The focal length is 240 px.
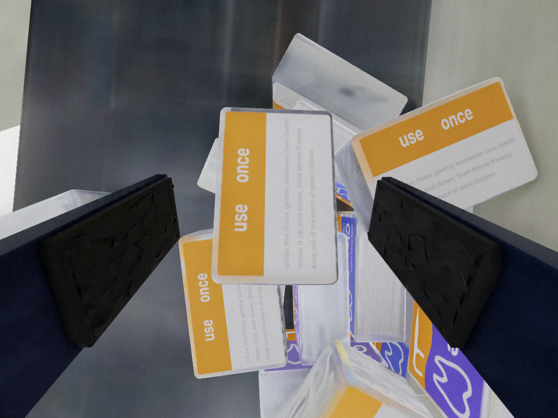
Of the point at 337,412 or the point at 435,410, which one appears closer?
the point at 337,412

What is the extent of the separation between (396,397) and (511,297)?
0.378 feet

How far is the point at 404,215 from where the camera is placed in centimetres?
6.9

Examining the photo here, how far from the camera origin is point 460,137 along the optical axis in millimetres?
119

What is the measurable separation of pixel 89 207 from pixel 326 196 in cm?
8.7

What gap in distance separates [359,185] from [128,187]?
0.342 feet

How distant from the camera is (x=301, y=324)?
0.503 ft

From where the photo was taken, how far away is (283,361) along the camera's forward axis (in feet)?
0.462

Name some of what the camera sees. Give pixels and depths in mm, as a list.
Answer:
- box (272, 212): 108 mm

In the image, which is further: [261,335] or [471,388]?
[261,335]

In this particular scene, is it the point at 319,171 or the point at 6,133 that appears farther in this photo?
the point at 6,133

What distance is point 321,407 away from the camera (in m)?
0.119

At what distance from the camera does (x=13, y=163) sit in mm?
583

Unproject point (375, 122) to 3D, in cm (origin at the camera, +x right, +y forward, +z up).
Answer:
(6.3, 15.3, 5.6)

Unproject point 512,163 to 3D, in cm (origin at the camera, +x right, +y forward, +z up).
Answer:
(11.9, 12.0, 2.3)

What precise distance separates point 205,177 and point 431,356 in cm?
16.9

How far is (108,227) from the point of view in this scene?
2.13 inches

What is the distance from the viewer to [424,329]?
139 mm
